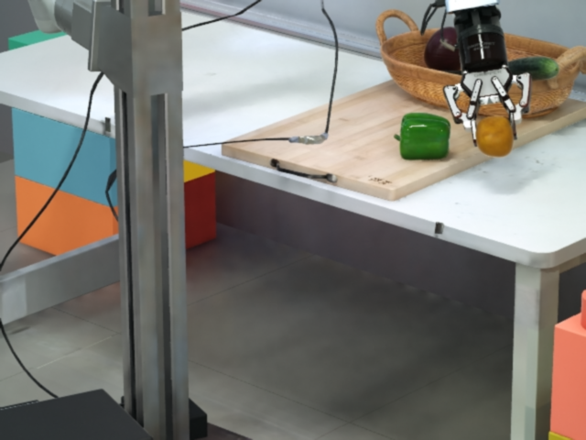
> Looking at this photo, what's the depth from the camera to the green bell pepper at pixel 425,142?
~3.64 meters
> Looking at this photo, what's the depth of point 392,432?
~4.03 meters
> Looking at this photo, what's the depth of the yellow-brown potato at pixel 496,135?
~3.52 meters
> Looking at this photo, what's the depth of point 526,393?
~3.44 meters
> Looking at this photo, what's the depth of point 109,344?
~4.40 meters
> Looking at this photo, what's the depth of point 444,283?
~4.60 meters
